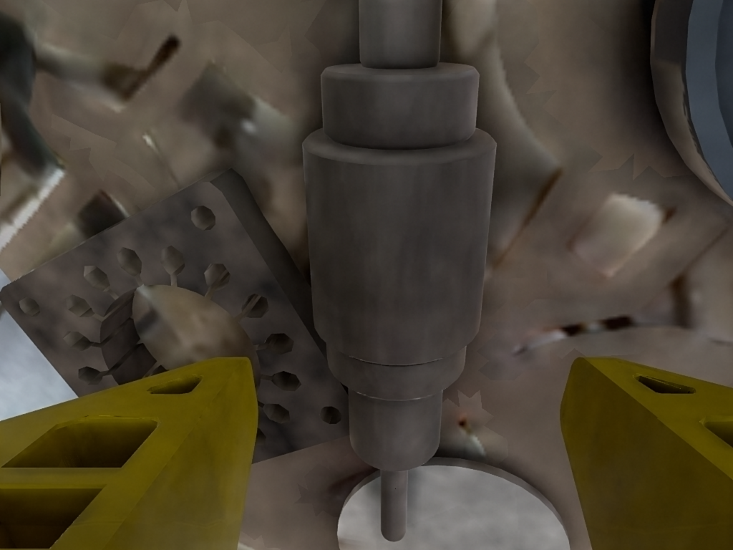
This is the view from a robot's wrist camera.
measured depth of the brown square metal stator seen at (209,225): 11.6 cm
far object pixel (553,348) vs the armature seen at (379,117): pixel (553,348)
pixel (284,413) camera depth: 13.7 cm
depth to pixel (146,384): 6.9 cm
